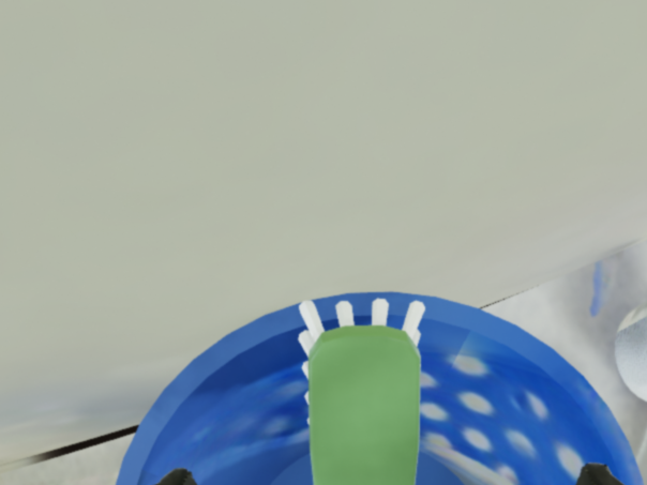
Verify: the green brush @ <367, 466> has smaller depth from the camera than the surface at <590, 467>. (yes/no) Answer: No
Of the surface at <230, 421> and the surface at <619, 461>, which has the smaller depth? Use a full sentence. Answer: The nearer to the camera, of the surface at <230, 421> and the surface at <619, 461>, is the surface at <619, 461>.
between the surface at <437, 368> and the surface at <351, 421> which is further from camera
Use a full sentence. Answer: Depth comparison of the surface at <437, 368> and the surface at <351, 421>: the farther is the surface at <437, 368>.
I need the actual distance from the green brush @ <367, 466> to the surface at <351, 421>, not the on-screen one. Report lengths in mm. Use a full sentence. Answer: The actual distance between the green brush @ <367, 466> and the surface at <351, 421> is close to 14 mm.
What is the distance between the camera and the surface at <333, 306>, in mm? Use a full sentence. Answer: The surface at <333, 306> lies at roughly 123 mm from the camera.
